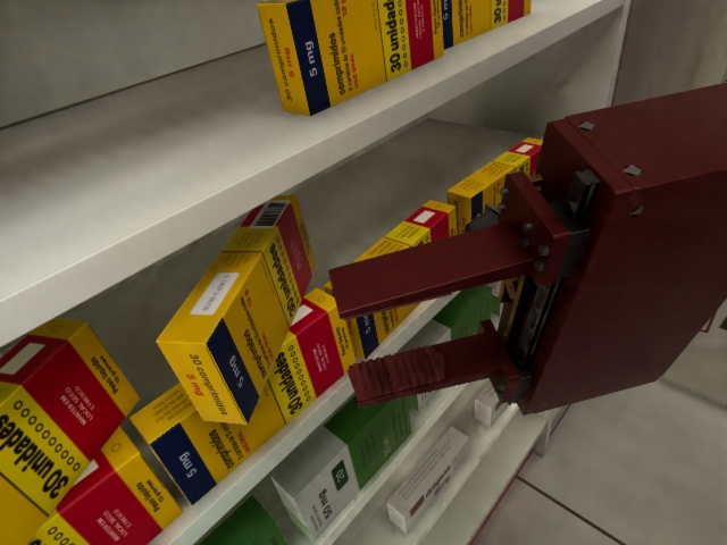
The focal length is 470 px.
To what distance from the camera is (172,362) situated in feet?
0.625

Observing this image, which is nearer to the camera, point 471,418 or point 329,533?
point 329,533

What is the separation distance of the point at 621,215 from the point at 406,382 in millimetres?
125

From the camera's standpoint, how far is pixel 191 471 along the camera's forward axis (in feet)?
0.751

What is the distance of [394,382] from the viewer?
0.756 ft

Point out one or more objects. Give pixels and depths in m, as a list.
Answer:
- green white box (331, 450): 0.335 m

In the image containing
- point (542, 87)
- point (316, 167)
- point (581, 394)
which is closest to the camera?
point (316, 167)

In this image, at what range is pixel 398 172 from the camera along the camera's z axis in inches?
20.37

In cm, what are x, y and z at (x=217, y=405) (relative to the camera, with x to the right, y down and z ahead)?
(-6.4, 5.8, 20.4)

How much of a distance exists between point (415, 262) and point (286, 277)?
0.315ft

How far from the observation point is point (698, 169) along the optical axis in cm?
14.4

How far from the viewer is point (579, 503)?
31.43 inches

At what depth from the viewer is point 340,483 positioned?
348 mm

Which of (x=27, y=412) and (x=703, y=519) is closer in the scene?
(x=27, y=412)

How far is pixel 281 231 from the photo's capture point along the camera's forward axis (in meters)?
0.248

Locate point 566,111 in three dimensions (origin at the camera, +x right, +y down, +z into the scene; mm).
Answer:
(221, -175, 509)

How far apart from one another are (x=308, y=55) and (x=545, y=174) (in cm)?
12.9

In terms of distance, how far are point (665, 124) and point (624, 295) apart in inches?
2.58
